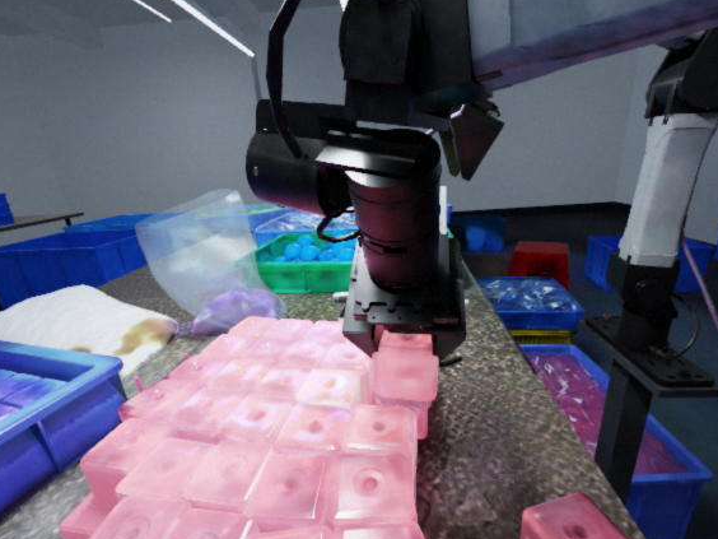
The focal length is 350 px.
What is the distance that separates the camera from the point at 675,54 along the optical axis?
1.521 ft

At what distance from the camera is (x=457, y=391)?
1.623 ft

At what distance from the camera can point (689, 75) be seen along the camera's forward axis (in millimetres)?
407

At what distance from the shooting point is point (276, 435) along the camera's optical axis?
300mm

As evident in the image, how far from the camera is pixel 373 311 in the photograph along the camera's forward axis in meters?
0.270

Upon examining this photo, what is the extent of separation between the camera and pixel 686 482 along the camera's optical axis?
767mm

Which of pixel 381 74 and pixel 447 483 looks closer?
pixel 381 74

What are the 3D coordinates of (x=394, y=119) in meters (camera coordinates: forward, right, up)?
(0.171, 0.017, 0.073)

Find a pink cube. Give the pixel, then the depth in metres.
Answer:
(327, 422), 0.306 metres

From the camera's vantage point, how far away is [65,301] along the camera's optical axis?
77.0 centimetres

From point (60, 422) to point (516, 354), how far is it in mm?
639

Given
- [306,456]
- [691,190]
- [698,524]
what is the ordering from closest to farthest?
[306,456] < [691,190] < [698,524]

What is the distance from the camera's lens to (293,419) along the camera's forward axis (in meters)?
0.309

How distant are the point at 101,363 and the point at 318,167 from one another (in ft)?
1.469

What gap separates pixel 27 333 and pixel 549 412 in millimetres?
920

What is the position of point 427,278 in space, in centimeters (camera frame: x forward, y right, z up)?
(26.1, 5.1, -0.7)

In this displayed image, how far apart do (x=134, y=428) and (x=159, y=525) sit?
11.8cm

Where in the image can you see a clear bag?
(200, 229)

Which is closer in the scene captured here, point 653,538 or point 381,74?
point 381,74
